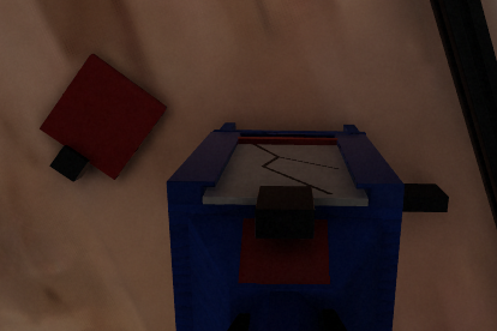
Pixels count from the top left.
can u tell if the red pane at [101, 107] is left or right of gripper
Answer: left
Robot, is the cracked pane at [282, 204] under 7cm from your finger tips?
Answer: Yes
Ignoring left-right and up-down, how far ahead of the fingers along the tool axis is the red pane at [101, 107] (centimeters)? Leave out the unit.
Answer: 12.8
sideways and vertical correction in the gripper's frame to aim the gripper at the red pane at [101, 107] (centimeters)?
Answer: left: 11.9 / up: 3.5
